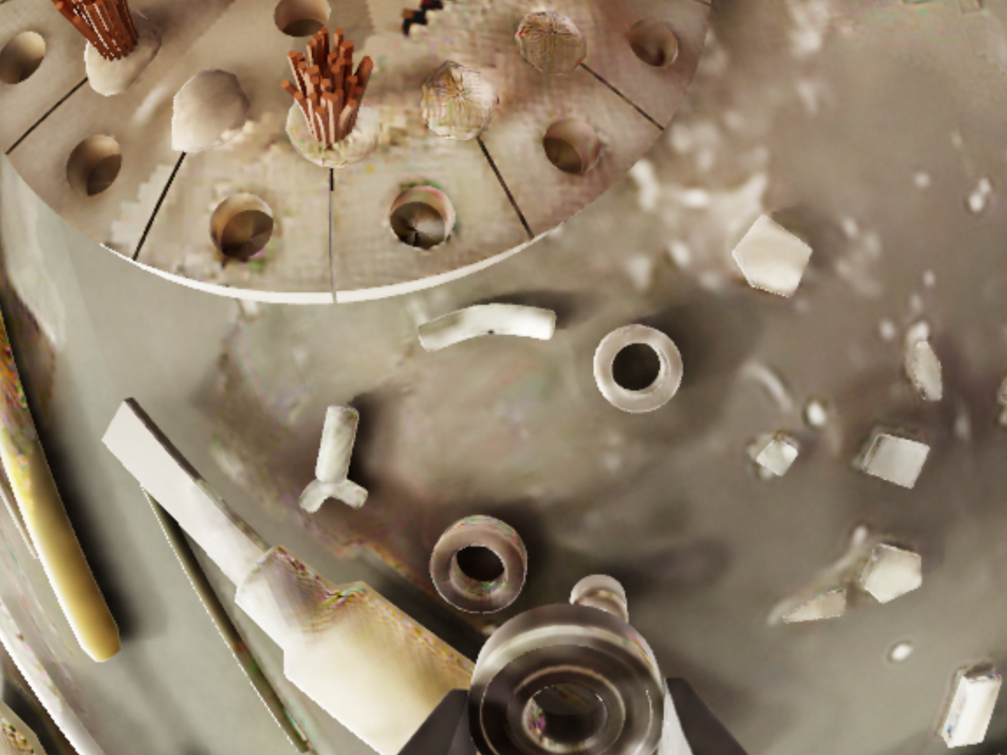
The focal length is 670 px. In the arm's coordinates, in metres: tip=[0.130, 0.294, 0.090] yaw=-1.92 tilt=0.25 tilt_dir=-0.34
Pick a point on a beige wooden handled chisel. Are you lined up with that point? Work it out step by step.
Beige wooden handled chisel: at (352, 657)
Going straight down, the gripper lands at: (568, 600)
Offset right in the picture ≈ -0.039 m
Offset up in the picture ≈ -0.001 m
Picture right, in the arm's axes = (cos(yaw), sin(yaw)) = (cos(-1.92), sin(-1.92)) = (-0.342, -0.940)
Picture up, in the arm's axes = (-sin(yaw), cos(yaw)) = (0.940, -0.342)
Move = offset right · picture right + offset up · picture up = -0.039 · (-0.342, -0.940) + (-0.001) · (0.940, -0.342) = (0.012, 0.037) m
Target = tip + move = (0.130, 0.294) + (0.012, 0.037) = (0.142, 0.331) m
Length of the move = √(0.012² + 0.037²) = 0.039 m
Lined up (within 0.02 m)? 0.039 ≥ 0.02, so no
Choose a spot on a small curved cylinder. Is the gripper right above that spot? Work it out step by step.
Small curved cylinder: at (478, 319)
Going straight down, the gripper lands at: (568, 600)
Offset right in the picture ≈ -0.016 m
Offset up in the picture ≈ 0.058 m
Picture right, in the arm's axes = (cos(yaw), sin(yaw)) = (cos(-1.92), sin(-1.92)) = (-0.342, -0.940)
Picture up, in the arm's axes = (-sin(yaw), cos(yaw)) = (0.940, -0.342)
Move = offset right · picture right + offset up · picture up = -0.016 · (-0.342, -0.940) + 0.058 · (0.940, -0.342) = (0.060, -0.005) m
Target = tip + move = (0.130, 0.294) + (0.060, -0.005) = (0.190, 0.289) m
Length of the move = √(0.060² + (-0.005)²) = 0.060 m
Lined up (within 0.02 m)? 0.060 ≥ 0.02, so no
